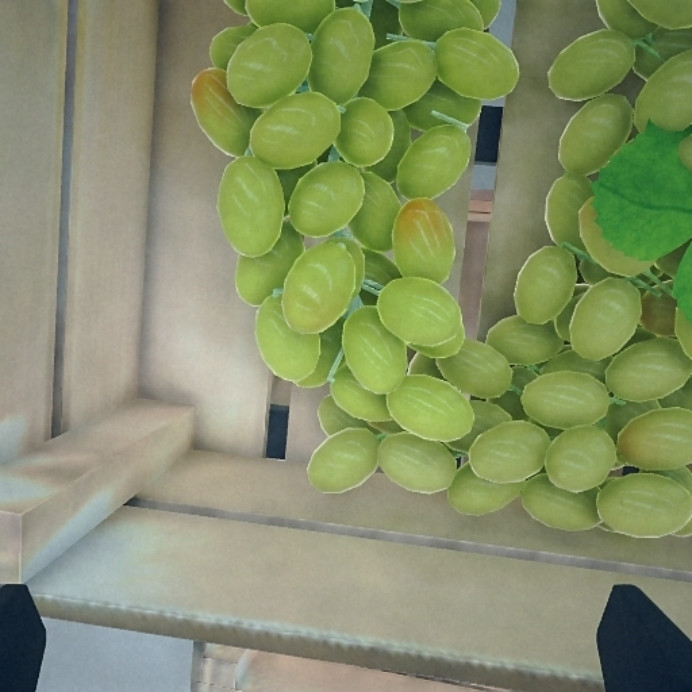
1. How far is pixel (389, 661) away from pixel (480, 498)?
A) 0.054 metres
B) 0.081 metres
B)
2. How far is pixel (57, 434) away from pixel (350, 577)?
A) 0.113 metres
B) 0.011 metres
C) 0.051 metres
D) 0.023 metres
A)
3. How far is pixel (334, 637) away from pixel (388, 453)?
A) 0.037 metres
B) 0.075 metres
B)
4. the camera and pixel (388, 453) more than 0.1 metres apart?
A) No
B) Yes
B)
5. Is pixel (480, 498) located more distant from the camera compared to pixel (334, 637)?
A) No
B) Yes
B)
6. More than 0.5 metres between the camera and pixel (350, 577)?
A) No
B) Yes
A)
